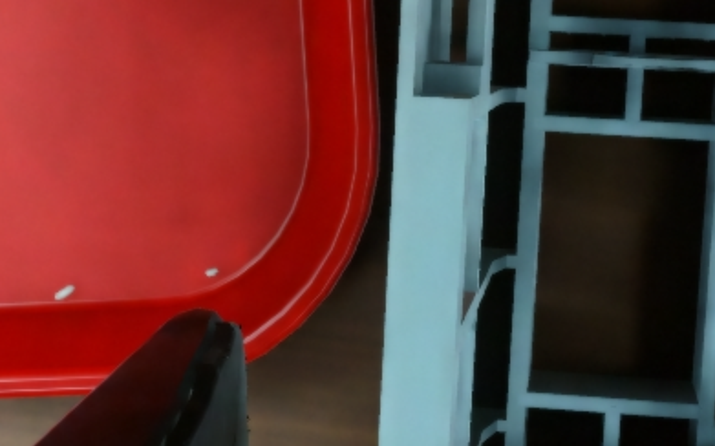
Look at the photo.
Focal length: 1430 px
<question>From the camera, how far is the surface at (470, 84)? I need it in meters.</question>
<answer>0.199 meters</answer>
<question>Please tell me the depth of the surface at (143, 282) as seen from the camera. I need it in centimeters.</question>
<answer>29.4 centimeters</answer>
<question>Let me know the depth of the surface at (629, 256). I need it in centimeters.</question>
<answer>28.2 centimeters</answer>
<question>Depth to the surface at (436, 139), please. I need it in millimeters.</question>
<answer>183 millimeters</answer>
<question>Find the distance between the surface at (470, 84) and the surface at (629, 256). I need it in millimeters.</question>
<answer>95 millimeters</answer>
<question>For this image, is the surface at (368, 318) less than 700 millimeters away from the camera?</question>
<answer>Yes</answer>
